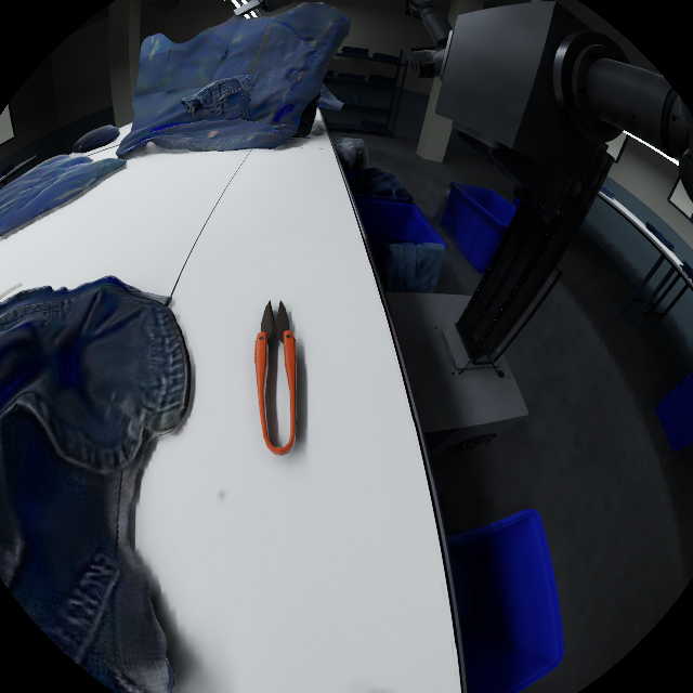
(1) For this image, determine the depth of the orange handled thread snips at (261, 360).
1: 223 millimeters
2: 156 millimeters
3: 456 millimeters
4: 319 millimeters
Solution: 2: 156 millimeters
(2) How far into the scene is the spot at pixel (415, 230), counting from the camera?
1: 1372 millimeters
2: 772 millimeters
Solution: 1: 1372 millimeters
(3) i need the depth for the spot at pixel (278, 328)
1: 178 millimeters
2: 119 millimeters
Solution: 1: 178 millimeters
(4) Under 100 millimeters from the camera, the denim garment at (72, 181)?
1: No
2: Yes
Solution: 1: No
(5) Estimate how far the denim garment at (72, 181) lies from the orange handled thread snips at (261, 360) in the physical scene.
1: 155 millimeters
2: 310 millimeters
3: 622 millimeters
4: 1245 millimeters
Solution: 3: 622 millimeters
